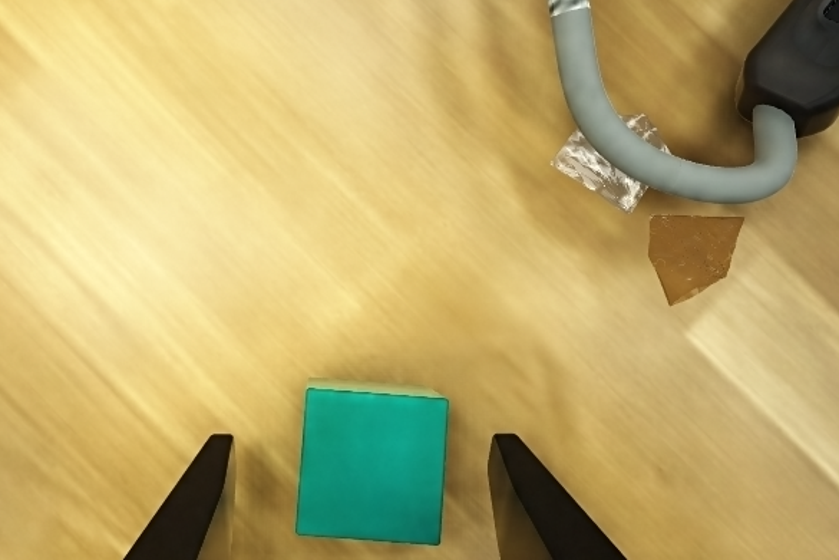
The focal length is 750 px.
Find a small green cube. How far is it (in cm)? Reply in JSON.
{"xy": [347, 442], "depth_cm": 13.1}
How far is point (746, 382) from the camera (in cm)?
15.8
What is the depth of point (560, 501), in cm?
11.9
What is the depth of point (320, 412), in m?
0.132
